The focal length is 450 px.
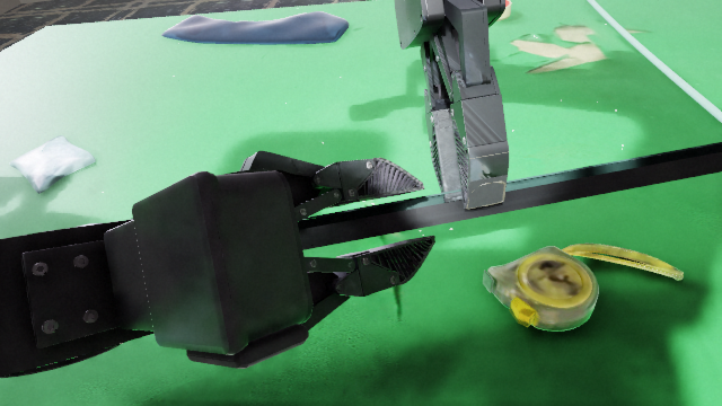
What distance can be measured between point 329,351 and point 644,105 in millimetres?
494

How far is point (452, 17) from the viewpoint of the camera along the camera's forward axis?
0.275m

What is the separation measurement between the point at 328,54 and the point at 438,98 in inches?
19.36

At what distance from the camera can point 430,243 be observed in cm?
30.9

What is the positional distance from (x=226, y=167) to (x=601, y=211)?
408 mm

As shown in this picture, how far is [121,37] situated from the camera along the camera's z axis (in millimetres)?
986

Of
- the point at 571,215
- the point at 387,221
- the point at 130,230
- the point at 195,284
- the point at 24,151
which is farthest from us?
the point at 24,151

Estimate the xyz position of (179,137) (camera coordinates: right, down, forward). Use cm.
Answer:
(-24.5, -8.9, 61.3)

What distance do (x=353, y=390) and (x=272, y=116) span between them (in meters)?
0.425

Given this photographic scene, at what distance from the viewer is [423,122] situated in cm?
58.1

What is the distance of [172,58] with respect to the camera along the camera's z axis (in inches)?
33.69

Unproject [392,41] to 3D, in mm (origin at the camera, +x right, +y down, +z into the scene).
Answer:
(56, -291, 814)

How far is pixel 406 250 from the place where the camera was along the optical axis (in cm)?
29.3

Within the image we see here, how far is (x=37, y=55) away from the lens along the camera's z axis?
0.944m

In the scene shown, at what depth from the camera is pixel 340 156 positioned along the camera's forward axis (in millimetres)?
539

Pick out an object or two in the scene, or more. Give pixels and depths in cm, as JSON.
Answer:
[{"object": "black metal frame bar", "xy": [379, 221], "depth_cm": 30.6}, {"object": "navy cloth", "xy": [211, 31], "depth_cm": 91.9}, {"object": "tape measure", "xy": [544, 273], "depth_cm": 33.9}, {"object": "thin pale rod", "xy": [645, 52], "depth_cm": 66.1}]

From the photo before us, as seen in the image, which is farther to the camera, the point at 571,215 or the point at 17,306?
the point at 571,215

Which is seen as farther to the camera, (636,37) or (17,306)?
(636,37)
